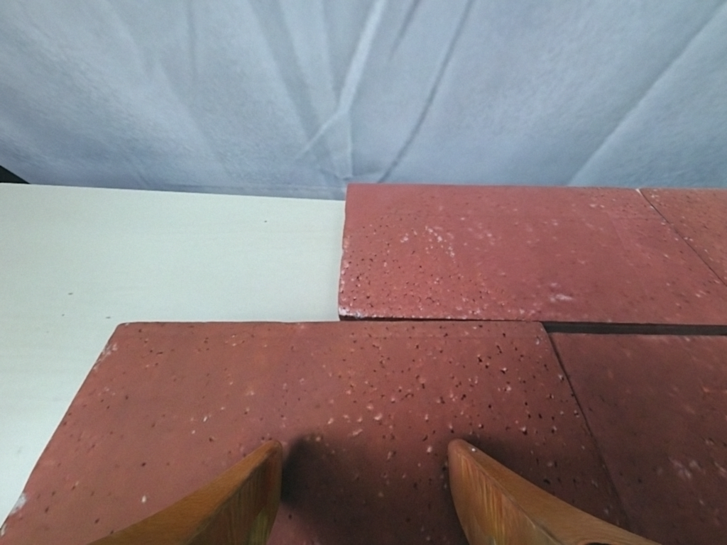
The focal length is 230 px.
For this image, determine the depth of pixel [18, 287]. ~198 millimeters.
Could you estimate how far pixel [200, 221] is from the camera? ~239 millimeters.
camera to pixel [259, 371] distance pls ~116 millimeters.
What depth would a depth sensor at the camera report for pixel [434, 314]? ~133 millimeters.
Farther one, pixel [10, 471] or pixel [696, 447]? Pixel [10, 471].
Kindly provide the distance between pixel [200, 221] and pixel [10, 471]. ~201 millimeters.
distance pixel [434, 314] and pixel [166, 453] ~140 millimeters.
